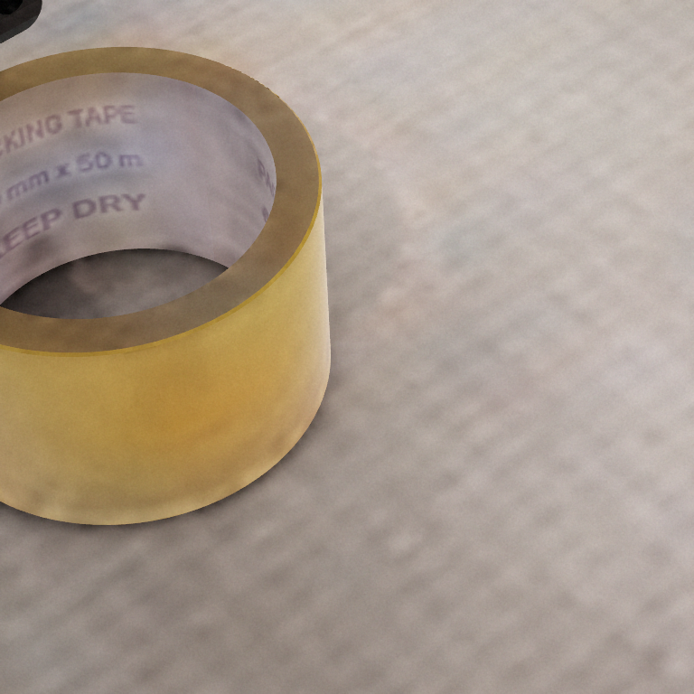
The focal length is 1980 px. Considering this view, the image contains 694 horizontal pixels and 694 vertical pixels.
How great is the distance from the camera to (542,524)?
429mm

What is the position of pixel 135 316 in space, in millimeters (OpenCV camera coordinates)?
(-42, -6, 396)

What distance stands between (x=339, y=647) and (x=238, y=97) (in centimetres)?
12.3

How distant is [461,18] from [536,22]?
0.067 ft

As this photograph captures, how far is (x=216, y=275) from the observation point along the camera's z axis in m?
0.482

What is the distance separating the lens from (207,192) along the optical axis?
1.530ft

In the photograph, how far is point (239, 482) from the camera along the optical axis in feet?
1.425

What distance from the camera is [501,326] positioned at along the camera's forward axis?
0.467 m

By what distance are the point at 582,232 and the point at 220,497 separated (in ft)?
0.386

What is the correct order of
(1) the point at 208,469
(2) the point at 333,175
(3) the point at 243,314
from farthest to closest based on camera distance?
(2) the point at 333,175 > (1) the point at 208,469 > (3) the point at 243,314

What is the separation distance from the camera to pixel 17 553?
1.404ft

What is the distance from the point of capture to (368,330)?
0.468 m

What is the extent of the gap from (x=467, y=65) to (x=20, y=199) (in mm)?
134

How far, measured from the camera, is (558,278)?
1.565 ft

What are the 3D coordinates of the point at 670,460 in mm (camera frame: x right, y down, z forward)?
(71, 25, 439)

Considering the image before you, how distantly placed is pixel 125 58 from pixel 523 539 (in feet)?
0.460

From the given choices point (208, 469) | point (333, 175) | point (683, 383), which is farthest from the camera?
point (333, 175)

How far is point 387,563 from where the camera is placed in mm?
423

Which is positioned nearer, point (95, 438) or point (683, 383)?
point (95, 438)

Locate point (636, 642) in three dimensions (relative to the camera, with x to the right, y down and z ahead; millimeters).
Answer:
(60, 61, 408)

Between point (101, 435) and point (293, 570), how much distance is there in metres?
0.051

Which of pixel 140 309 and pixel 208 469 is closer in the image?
pixel 208 469

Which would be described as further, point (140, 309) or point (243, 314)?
point (140, 309)
